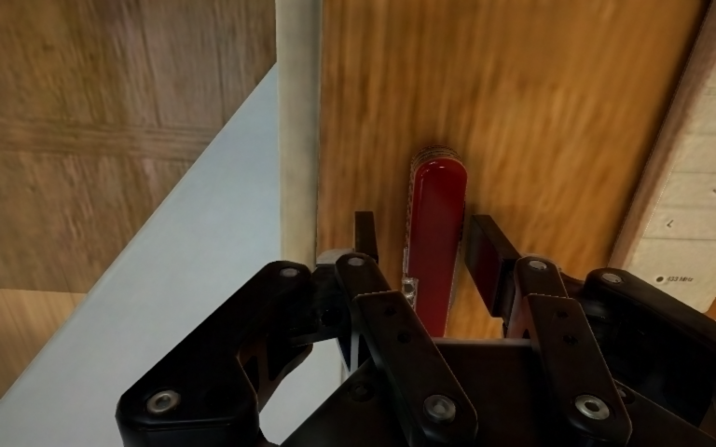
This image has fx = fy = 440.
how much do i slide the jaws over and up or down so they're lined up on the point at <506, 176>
right by 3.4 cm, then up by 2.1 cm
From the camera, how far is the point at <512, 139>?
16.4 cm
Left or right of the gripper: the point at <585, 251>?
right
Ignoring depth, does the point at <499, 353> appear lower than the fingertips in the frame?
yes
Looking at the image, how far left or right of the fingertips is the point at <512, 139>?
right by 3.3 cm
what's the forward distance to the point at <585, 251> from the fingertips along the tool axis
1.2 cm
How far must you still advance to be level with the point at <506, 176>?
0.9 cm
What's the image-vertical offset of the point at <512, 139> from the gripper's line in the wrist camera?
up by 3.6 cm
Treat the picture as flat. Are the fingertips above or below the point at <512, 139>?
below
